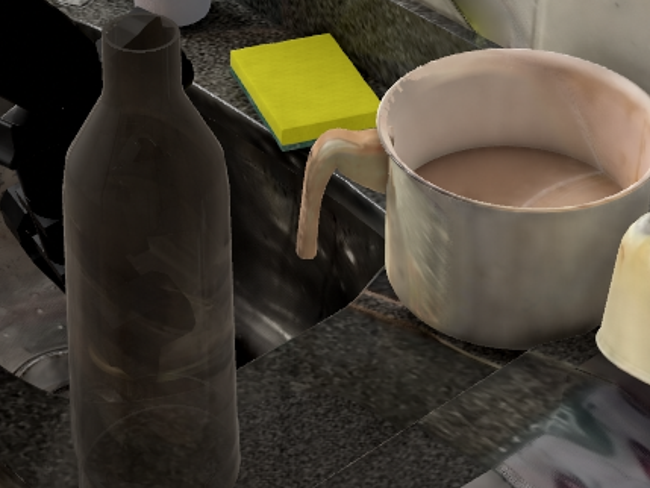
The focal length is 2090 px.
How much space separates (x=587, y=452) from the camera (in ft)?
3.692

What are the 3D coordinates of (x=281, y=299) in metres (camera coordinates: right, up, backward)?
(-0.031, -0.039, -1.472)

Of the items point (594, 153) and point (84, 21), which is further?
point (84, 21)

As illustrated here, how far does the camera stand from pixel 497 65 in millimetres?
1272

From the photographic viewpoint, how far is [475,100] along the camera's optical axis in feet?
4.207

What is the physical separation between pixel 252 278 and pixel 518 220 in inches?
14.81

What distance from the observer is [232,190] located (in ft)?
4.837

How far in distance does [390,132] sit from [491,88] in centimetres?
10.4

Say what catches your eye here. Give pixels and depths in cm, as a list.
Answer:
- cream pot [493,259]: 116.9 cm
- dark grey container [121,194]: 98.0 cm

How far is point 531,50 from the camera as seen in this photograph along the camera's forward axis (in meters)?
1.272

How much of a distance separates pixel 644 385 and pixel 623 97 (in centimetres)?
18.5

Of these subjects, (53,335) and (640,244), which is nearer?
(640,244)

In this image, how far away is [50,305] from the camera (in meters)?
1.522

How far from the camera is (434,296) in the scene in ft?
3.954

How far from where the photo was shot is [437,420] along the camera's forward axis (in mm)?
1137

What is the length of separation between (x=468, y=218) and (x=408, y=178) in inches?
1.77

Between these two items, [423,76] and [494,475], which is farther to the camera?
[423,76]

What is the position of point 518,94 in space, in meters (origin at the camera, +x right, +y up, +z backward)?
(0.119, 0.092, -1.284)
